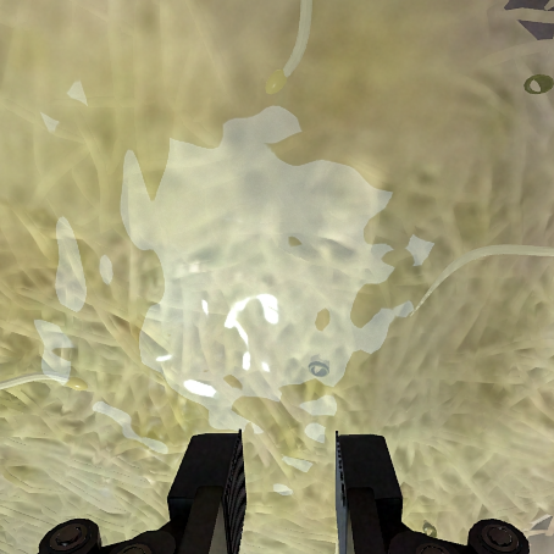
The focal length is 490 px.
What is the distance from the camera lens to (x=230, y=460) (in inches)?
3.04

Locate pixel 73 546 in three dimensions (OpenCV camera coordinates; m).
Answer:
(-0.026, 0.036, 0.061)

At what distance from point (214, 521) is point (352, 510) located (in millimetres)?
19

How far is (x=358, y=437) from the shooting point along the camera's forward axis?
0.272ft

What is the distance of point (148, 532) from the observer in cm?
6.3

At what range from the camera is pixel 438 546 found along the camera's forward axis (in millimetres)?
59

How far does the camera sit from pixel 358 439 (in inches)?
3.22

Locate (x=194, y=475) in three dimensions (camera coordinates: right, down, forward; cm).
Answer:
(-1.3, 3.2, 7.4)

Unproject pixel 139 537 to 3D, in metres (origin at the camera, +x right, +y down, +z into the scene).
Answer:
(-0.018, 0.036, 0.062)

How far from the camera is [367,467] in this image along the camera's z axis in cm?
7.5

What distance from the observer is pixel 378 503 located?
0.07 m

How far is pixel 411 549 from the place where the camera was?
0.06 meters

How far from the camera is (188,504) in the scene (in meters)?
0.07
